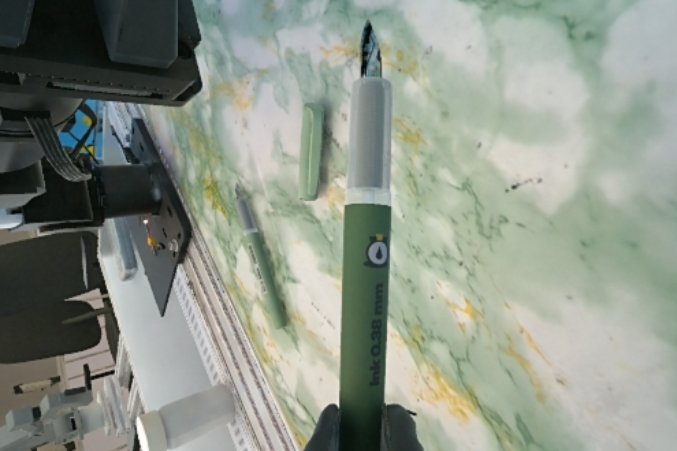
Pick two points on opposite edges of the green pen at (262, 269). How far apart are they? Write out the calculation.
Physical size ≈ 12.6 cm
Edge pixels: (235, 181), (280, 327)
Size in the image = sqrt((280 - 235)^2 + (327 - 181)^2) = 153 px
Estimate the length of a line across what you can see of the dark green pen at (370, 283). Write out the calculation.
Physical size ≈ 1.1 cm
Edge pixels: (341, 283), (388, 284)
Size in the image = sqrt((388 - 341)^2 + (284 - 283)^2) = 47 px
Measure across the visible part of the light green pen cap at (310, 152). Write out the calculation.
Physical size ≈ 5.9 cm
Edge pixels: (307, 200), (314, 102)
Size in the image = sqrt((314 - 307)^2 + (200 - 102)^2) = 98 px
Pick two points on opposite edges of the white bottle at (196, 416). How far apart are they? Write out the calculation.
Physical size ≈ 4.2 cm
Edge pixels: (188, 395), (204, 434)
Size in the image = sqrt((204 - 188)^2 + (434 - 395)^2) = 42 px
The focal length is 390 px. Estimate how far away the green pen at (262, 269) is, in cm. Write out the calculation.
Distance = focal length * physical size / size in the image = 390 * 12.6 / 153 = 32.1 cm
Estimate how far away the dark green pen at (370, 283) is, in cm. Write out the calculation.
Distance = focal length * physical size / size in the image = 390 * 1.1 / 47 = 9.1 cm
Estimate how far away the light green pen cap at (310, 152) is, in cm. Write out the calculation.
Distance = focal length * physical size / size in the image = 390 * 5.9 / 98 = 23.5 cm
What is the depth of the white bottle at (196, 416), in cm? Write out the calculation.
Distance = focal length * physical size / size in the image = 390 * 4.2 / 42 = 39.0 cm
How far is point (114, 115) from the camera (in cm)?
63.0
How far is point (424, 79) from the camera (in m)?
0.182
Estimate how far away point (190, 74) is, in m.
0.138
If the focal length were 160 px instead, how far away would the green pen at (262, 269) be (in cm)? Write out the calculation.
Distance = focal length * physical size / size in the image = 160 * 12.6 / 153 = 13.2 cm
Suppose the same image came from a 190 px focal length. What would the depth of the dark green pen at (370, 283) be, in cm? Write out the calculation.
Distance = focal length * physical size / size in the image = 190 * 1.1 / 47 = 4.4 cm
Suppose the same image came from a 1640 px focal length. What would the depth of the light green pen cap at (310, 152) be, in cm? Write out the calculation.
Distance = focal length * physical size / size in the image = 1640 * 5.9 / 98 = 98.7 cm
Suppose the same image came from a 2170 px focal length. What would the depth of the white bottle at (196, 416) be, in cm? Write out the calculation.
Distance = focal length * physical size / size in the image = 2170 * 4.2 / 42 = 217.0 cm
